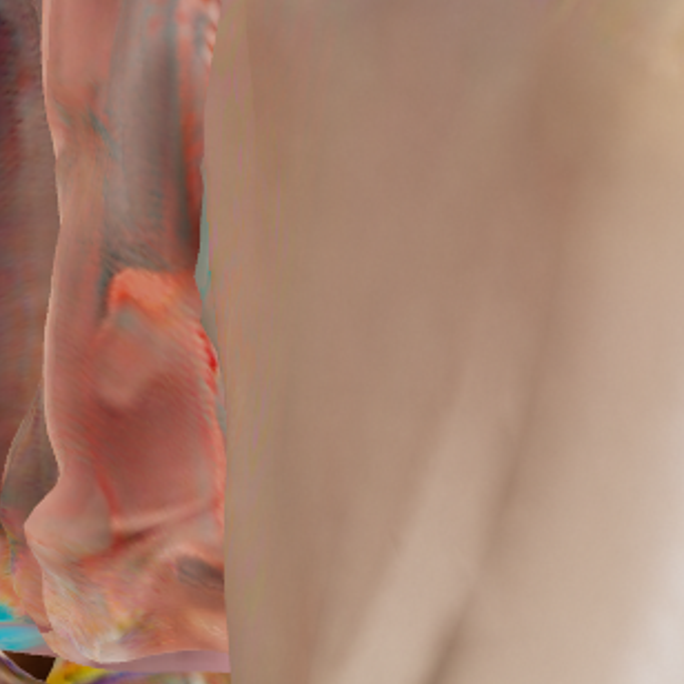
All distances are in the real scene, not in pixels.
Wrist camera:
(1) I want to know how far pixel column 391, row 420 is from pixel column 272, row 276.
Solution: roughly 46 mm
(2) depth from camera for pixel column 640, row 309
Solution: roughly 92 mm
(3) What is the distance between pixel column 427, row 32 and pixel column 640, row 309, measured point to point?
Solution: roughly 35 mm
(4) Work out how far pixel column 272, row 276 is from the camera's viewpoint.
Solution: roughly 153 mm
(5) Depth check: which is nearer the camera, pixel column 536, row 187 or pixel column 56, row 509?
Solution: pixel column 536, row 187
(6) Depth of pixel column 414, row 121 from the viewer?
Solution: roughly 117 mm
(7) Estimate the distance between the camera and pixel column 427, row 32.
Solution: roughly 117 mm
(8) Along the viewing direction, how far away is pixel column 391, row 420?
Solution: roughly 110 mm
